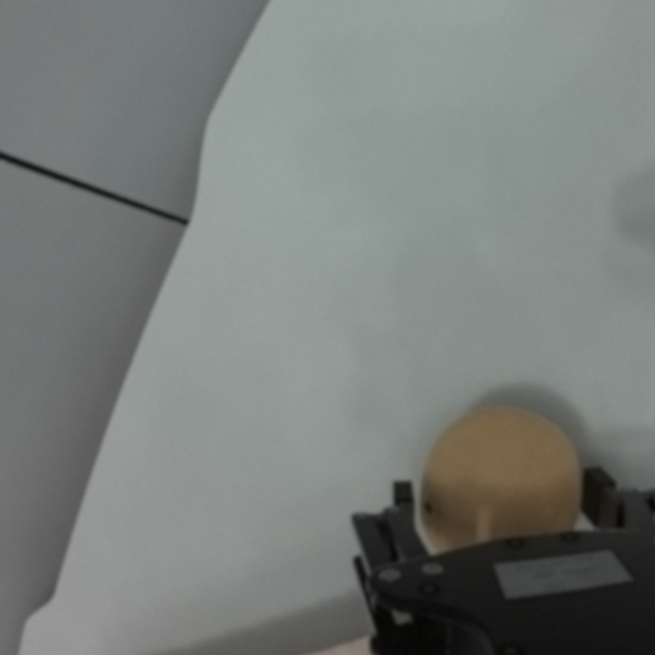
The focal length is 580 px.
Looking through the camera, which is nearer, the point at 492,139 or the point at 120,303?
the point at 492,139

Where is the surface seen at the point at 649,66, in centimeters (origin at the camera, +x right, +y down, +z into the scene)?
(13.4, -10.6, 19.9)

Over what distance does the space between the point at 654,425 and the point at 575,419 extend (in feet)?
0.10

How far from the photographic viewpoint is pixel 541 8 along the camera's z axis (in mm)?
224

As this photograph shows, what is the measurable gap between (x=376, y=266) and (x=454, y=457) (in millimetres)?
102

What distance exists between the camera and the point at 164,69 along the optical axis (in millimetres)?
283

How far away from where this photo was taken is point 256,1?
30.8 cm

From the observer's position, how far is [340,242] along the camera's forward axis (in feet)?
0.87

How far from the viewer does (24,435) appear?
1.051 ft

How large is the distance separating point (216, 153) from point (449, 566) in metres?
0.25

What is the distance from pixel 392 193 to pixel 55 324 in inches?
7.83

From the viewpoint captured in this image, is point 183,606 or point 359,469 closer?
point 359,469

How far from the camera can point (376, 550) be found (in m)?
0.15

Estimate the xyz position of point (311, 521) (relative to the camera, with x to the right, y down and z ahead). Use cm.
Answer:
(-0.8, 9.0, 26.1)

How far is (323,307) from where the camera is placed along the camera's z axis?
0.877 ft

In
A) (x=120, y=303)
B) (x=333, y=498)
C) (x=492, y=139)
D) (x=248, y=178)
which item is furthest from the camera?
(x=120, y=303)

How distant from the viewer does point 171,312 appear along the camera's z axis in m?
0.32

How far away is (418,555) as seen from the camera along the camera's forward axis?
14.4 cm

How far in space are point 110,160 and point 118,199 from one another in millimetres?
29

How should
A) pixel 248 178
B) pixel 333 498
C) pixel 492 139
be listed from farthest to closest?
pixel 248 178, pixel 333 498, pixel 492 139

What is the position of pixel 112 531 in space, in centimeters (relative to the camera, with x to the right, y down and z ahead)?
(-13.2, 12.7, 32.8)
